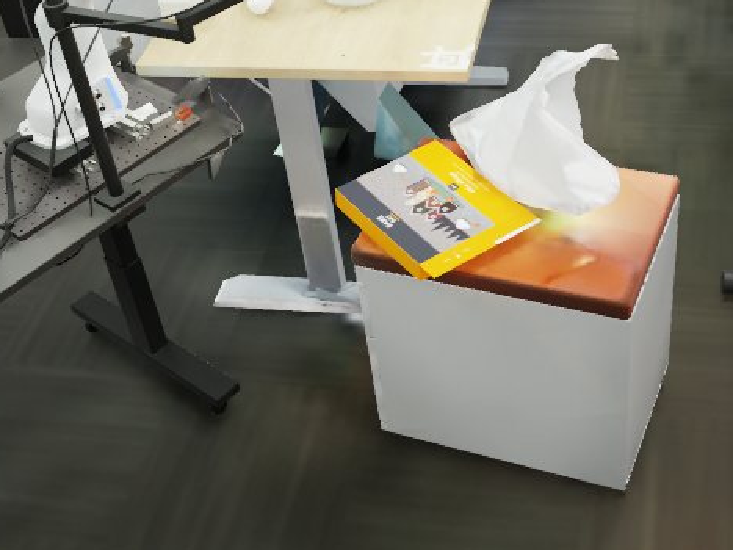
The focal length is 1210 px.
Query: Does the crumpled white sheet seen at column 512, row 140 appear closer to the camera than the surface at column 25, row 69 in this picture? Write 1 for yes and 0 for no.
Result: 1
Query: Give me the difference in range between the surface at column 514, row 46 and the surface at column 331, row 351, the first being farther. [metres] Answer in a sentence.
Result: It's 0.95 m deeper.
Query: Camera distance of the thin illustrated box seen at column 451, row 227? [metres] Tell me briefly.
Result: Maybe 2.32 m.
Query: Does the surface at column 274, row 173 fall at a range of less than 1.6 m from the camera? Write 1 for yes and 0 for no.
Result: 0
Query: Camera distance of the surface at column 578, row 312? [metres] Answer in a sentence.
Result: The surface at column 578, row 312 sits about 2.24 m away.
Query: Tell me how far it is between the surface at column 331, row 351 and the crumpled white sheet seen at column 512, row 140. [metres] Tell me briefly.
Result: Looks like 0.87 m.
